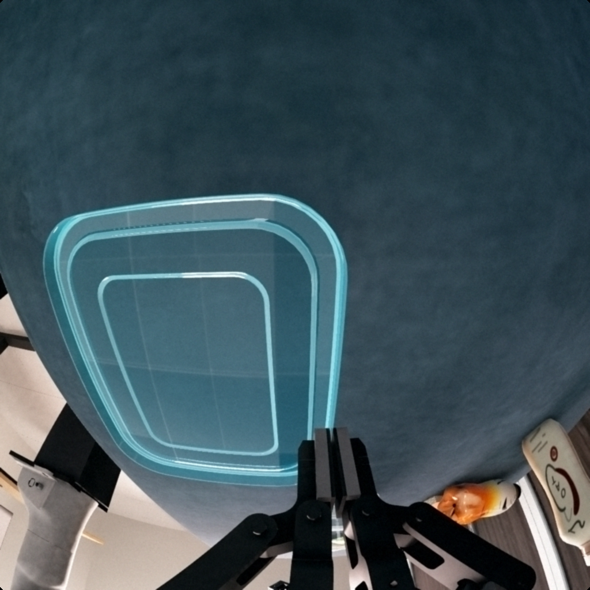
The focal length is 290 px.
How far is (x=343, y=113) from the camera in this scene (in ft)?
0.333

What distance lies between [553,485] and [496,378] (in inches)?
8.34

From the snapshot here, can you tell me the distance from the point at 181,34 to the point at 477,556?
0.737 feet

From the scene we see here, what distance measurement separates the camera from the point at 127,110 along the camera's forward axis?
0.312 feet

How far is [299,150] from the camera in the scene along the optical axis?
0.360 ft

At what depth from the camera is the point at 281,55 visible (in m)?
0.088

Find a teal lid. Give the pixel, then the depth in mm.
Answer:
(187, 291), 94 mm

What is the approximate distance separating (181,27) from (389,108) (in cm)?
9.8

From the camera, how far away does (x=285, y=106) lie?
0.100 m

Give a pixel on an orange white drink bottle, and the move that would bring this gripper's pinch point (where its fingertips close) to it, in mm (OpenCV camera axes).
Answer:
(467, 502), offset (219, 213, 152)

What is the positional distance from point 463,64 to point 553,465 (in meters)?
0.405

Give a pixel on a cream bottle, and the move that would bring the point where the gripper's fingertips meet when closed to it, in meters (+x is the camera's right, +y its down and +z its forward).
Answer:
(559,457), offset (0.301, 0.125, 0.081)

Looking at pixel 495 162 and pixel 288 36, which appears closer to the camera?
pixel 288 36

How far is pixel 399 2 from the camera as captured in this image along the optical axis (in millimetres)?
72

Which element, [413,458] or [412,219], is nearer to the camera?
[412,219]

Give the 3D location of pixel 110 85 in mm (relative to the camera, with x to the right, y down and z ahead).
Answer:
(-85, -97, 87)

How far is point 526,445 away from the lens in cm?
24.7

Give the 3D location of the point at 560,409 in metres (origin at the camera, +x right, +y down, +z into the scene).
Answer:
(0.352, 0.152, 0.240)

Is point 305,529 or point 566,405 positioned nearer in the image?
point 305,529

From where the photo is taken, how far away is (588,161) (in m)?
0.098
